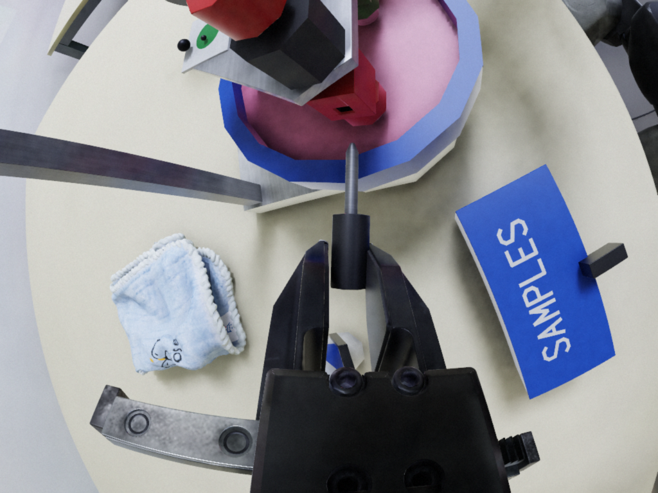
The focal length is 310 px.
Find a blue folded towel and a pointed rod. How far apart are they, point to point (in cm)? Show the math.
Blue folded towel: pixel (202, 323), depth ≈ 23.3 cm
Pointed rod: pixel (343, 266), depth ≈ 11.2 cm
Difference across the image ≈ 12.1 cm
Depth difference = 23.3 - 11.2 = 12.1 cm
Straight-line distance = √(difference across the image² + depth difference²) = √(12.1² + 12.1²) = 17.1 cm
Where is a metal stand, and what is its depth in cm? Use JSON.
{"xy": [37, 151], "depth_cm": 8.1}
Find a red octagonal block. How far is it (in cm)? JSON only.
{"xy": [381, 90], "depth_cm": 13.1}
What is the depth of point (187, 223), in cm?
29.9
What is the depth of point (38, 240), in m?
0.541
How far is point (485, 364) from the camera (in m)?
0.193
